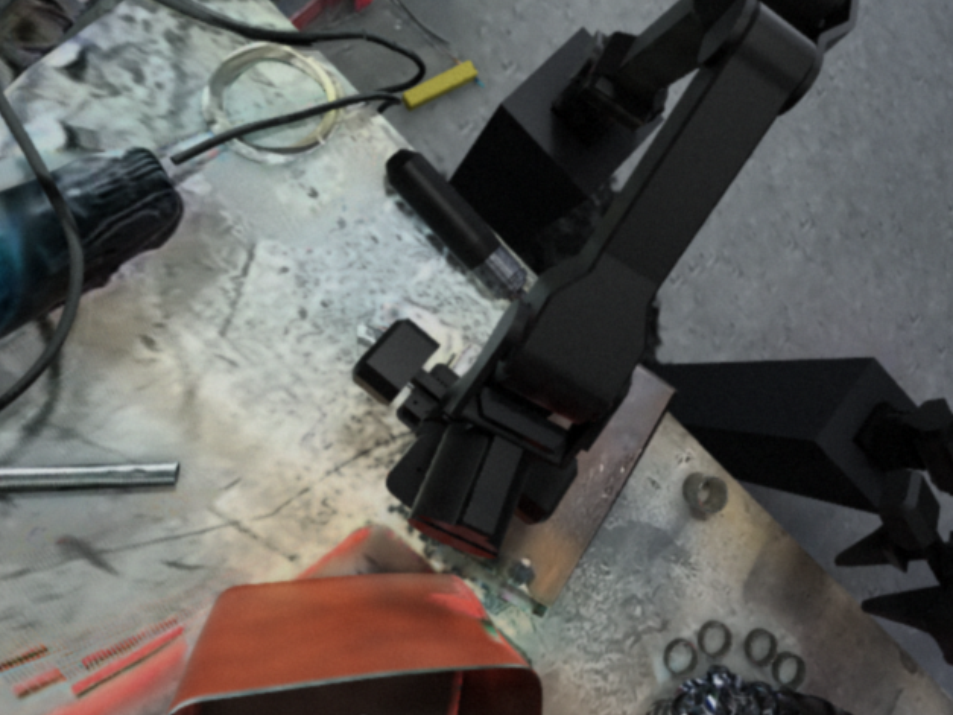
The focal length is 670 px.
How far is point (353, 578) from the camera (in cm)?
61.3
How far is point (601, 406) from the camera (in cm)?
35.6
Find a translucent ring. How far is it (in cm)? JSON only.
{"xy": [219, 85], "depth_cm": 62.2}
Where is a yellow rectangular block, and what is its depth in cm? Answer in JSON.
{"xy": [430, 88], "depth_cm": 129.1}
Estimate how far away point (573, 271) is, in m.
0.35
